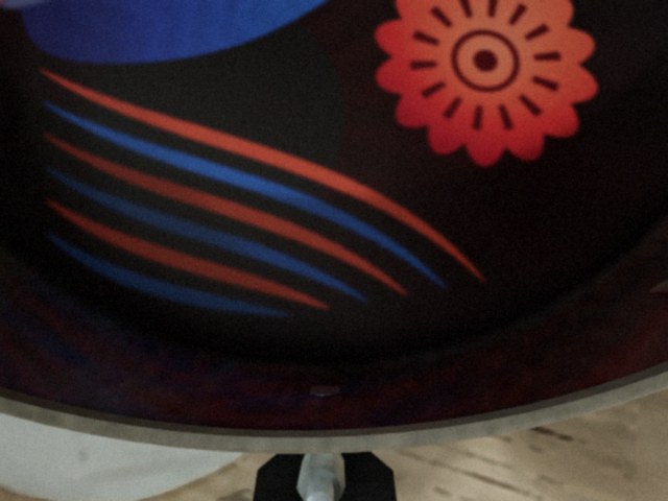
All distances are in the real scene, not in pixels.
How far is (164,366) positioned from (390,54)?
123mm

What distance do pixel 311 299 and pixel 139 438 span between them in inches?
3.49

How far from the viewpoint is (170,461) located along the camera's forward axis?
0.699 feet

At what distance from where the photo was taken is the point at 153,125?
15.4 cm

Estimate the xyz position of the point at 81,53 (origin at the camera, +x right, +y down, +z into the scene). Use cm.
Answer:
(-8.8, -6.8, 15.7)

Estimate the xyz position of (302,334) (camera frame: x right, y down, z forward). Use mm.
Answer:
(-10, 27, 146)

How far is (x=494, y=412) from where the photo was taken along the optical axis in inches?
2.52

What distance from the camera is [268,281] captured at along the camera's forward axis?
148mm

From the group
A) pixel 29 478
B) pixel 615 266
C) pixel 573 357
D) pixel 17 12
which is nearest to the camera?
pixel 573 357

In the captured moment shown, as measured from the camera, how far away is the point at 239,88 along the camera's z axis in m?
0.155

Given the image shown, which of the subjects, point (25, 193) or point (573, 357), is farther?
point (25, 193)

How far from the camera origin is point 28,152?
0.153m

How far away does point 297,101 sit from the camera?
0.507 feet

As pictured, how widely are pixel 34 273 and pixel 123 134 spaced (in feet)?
0.175

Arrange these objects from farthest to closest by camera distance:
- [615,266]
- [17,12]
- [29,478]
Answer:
[29,478] → [17,12] → [615,266]

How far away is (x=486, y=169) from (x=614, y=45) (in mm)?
64

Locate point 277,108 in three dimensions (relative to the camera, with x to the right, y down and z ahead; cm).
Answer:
(-1.9, -4.9, 15.4)

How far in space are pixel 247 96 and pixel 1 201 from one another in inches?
3.53

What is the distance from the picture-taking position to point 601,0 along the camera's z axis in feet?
0.520

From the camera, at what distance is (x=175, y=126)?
15.4 cm

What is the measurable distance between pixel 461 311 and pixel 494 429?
0.288 ft

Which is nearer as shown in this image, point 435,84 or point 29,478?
point 435,84

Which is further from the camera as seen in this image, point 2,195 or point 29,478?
point 29,478
